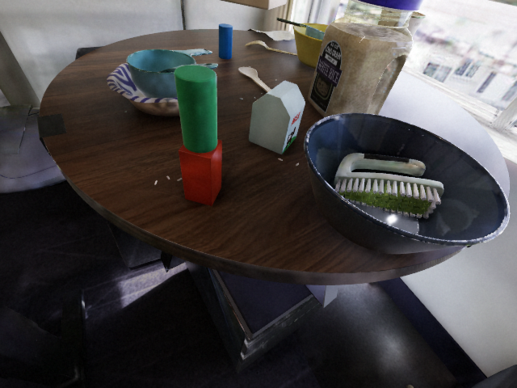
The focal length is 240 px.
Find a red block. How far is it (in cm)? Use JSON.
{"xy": [197, 175], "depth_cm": 21.7}
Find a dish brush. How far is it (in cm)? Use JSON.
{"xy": [408, 187], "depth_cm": 24.0}
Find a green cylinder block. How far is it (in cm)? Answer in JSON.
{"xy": [201, 125], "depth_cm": 18.4}
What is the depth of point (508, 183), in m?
0.34
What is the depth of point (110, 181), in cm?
25.1
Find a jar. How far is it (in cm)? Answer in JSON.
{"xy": [358, 52], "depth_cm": 31.2}
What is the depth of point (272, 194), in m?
0.27
